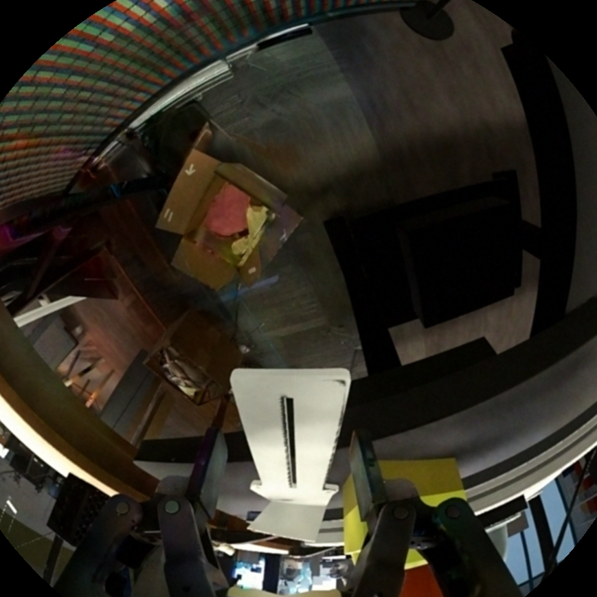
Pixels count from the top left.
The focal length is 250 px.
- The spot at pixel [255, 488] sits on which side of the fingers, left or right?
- left
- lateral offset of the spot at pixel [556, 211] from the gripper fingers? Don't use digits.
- right one hundred forty-five millimetres
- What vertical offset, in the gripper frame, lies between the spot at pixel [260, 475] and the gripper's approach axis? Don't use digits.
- down forty-seven millimetres
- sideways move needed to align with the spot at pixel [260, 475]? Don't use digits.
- left eighteen millimetres
